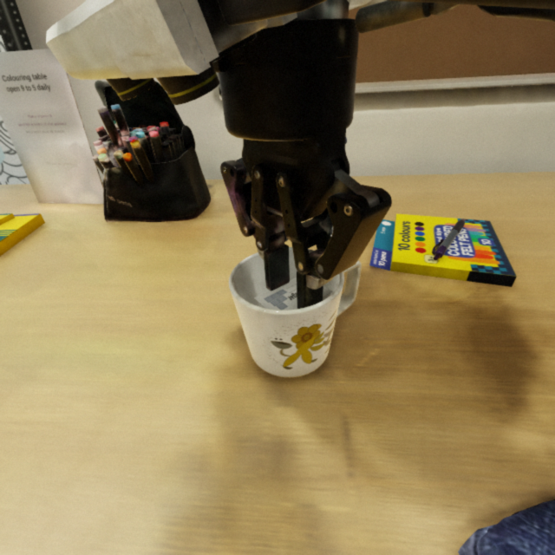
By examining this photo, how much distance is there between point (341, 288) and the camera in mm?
236

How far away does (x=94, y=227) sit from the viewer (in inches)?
22.67

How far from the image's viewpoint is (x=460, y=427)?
0.233 metres

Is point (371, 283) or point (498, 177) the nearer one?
point (371, 283)

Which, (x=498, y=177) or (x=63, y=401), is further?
(x=498, y=177)

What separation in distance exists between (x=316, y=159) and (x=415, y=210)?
470 millimetres

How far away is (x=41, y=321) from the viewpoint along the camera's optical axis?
36.1 centimetres

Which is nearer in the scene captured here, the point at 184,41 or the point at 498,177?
the point at 184,41

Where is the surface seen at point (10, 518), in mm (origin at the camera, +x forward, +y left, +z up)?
(200, 172, -156)

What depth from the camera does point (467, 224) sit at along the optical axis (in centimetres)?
47.6

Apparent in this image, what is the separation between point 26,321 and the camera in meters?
0.362

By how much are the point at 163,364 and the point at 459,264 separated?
1.186 feet

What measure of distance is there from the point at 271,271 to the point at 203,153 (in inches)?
25.88

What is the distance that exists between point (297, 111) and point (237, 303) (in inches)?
5.51

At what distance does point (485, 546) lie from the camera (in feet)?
0.531

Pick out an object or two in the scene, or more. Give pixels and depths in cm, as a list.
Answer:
- dark pen (443,246): 40.4 cm
- yellow box (14,234): 52.9 cm

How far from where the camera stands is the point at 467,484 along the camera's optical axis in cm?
20.2

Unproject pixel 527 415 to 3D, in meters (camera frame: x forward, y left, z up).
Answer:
(0.238, -0.193, -0.107)
